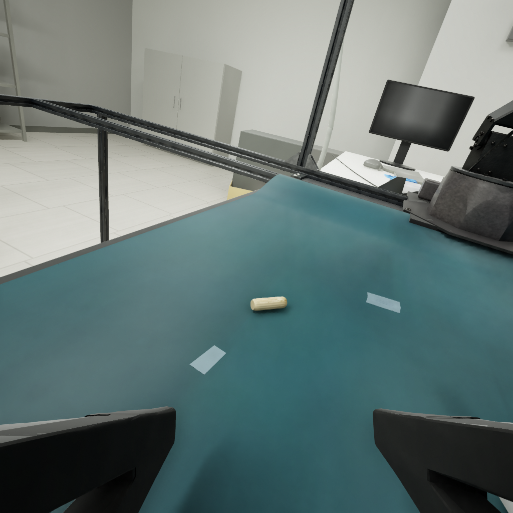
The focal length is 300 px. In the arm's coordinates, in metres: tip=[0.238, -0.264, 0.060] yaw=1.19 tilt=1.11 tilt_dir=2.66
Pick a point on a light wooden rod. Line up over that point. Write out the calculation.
Light wooden rod: pixel (268, 304)
Spot straight below the gripper: (252, 477)
Error right in the picture ≈ 0.009 m
Error up in the picture ≈ 0.099 m
Picture right, in the arm's axes = (cos(yaw), sin(yaw)) = (cos(1.19), sin(1.19)) = (0.372, 0.928)
Picture up, in the arm's axes = (-sin(yaw), cos(yaw)) = (-0.928, 0.372)
Move = error right * picture right + error up * picture up = 0.009 * (0.372, 0.928) + 0.099 * (-0.928, 0.372) = (-0.089, 0.045) m
Goal = tip + move = (0.238, -0.264) + (-0.089, 0.045) = (0.149, -0.219) m
Distance to move = sqrt((-0.089)^2 + 0.045^2) = 0.100 m
Lined up to begin with (within 0.02 m)? 0.100 >= 0.02, so no
